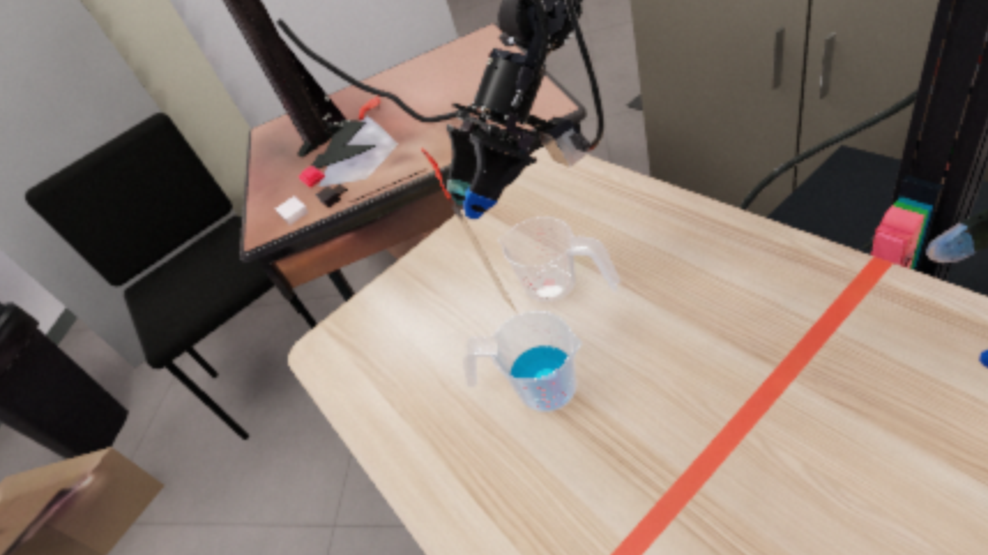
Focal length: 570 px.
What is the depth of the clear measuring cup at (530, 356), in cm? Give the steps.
Real size: about 12.1 cm
Opposite edges: (474, 336), (575, 373)
Size in pixels = sqrt((575 - 474)^2 + (373 - 336)^2) = 108 px
Distance from the camera = focal length * real size / size in pixels = 570 * 12.1 / 108 = 63.9 cm
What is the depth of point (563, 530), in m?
0.573
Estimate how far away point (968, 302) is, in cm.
60.0
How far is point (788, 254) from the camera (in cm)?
71.5
